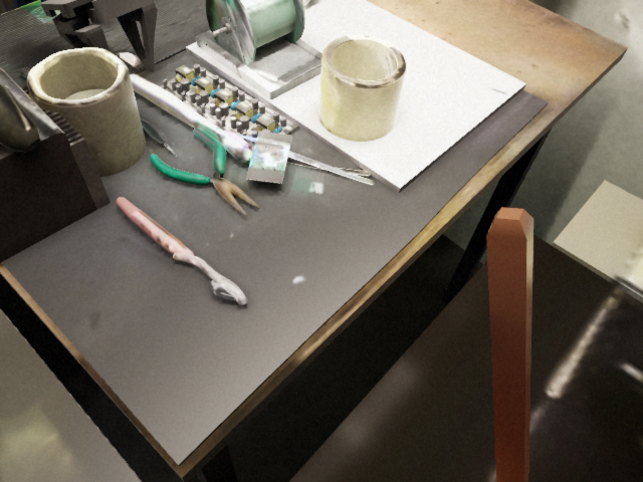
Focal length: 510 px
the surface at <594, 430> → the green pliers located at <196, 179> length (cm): 50.9
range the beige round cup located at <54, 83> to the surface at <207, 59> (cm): 20.6
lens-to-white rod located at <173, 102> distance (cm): 59.4
